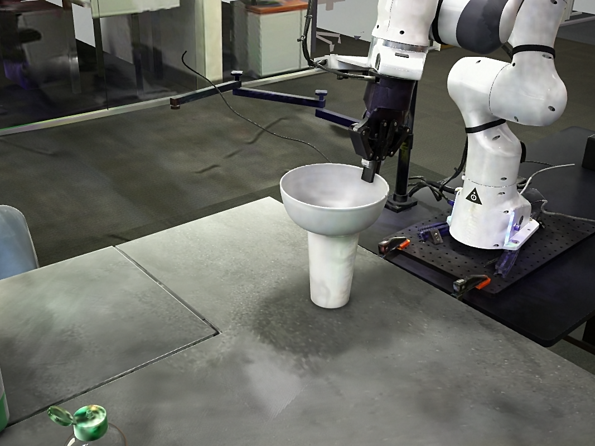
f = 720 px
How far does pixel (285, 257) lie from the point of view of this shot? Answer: about 134 centimetres
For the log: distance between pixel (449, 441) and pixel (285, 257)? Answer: about 52 centimetres
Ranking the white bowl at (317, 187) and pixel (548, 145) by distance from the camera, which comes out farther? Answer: pixel (548, 145)
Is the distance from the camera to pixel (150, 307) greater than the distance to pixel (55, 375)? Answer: yes
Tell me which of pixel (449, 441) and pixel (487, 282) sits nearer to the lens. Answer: pixel (449, 441)
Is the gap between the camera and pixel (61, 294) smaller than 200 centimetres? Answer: yes
